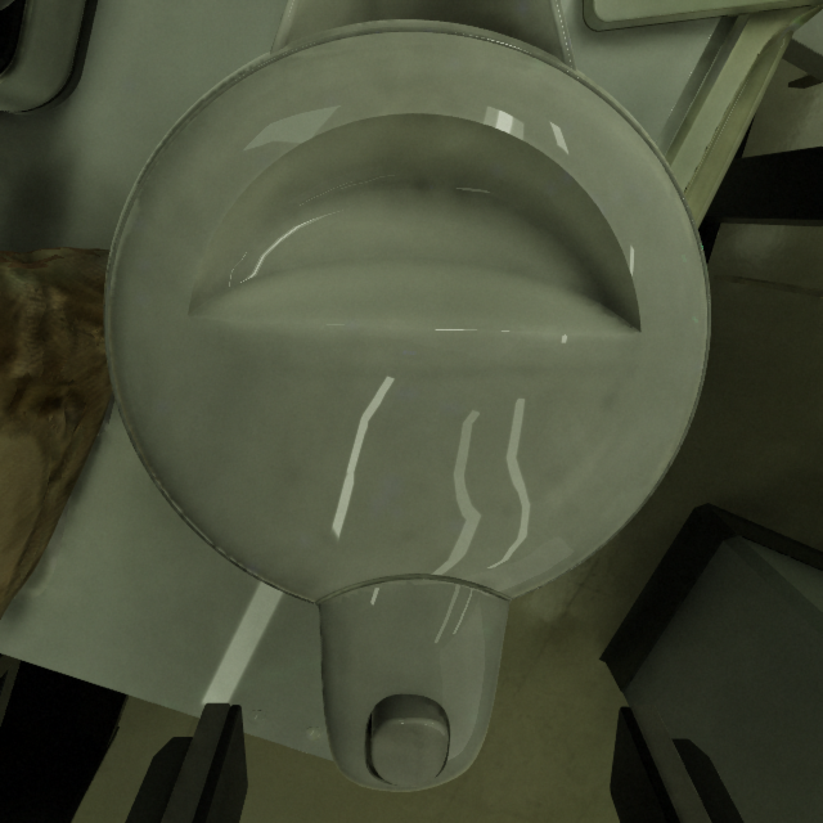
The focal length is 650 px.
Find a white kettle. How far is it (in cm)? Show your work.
Location: (419, 278)
Opposite edges: (244, 64), (570, 570)
Apparent span = sqrt((570 - 244)**2 + (570 - 64)**2) = 602 px
Real span ~ 10.1 cm
Distance from the camera = focal length * real span / apparent span = 650 * 10.1 / 602 = 10.9 cm
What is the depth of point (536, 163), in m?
0.103
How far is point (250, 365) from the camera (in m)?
0.100
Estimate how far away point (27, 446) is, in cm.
27.4
